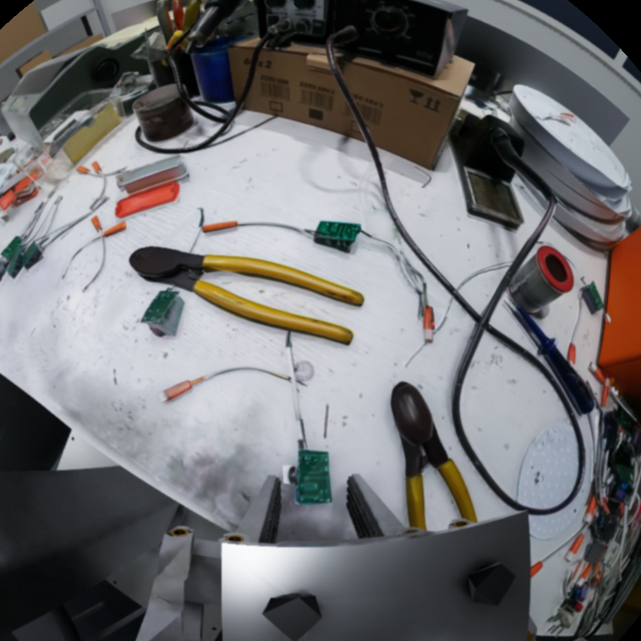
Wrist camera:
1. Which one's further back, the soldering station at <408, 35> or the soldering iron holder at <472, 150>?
The soldering iron holder.
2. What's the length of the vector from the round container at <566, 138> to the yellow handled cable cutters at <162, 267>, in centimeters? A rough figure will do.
Roughly 48 cm.
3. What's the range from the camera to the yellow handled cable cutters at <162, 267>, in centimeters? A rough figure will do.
Roughly 21 cm.
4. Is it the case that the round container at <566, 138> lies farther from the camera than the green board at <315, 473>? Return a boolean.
True
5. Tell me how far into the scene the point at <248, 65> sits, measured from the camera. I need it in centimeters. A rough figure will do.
Roughly 25 cm.
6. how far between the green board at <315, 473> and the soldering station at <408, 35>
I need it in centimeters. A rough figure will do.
Roughly 36 cm.
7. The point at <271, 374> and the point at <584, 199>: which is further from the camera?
The point at <584, 199>.
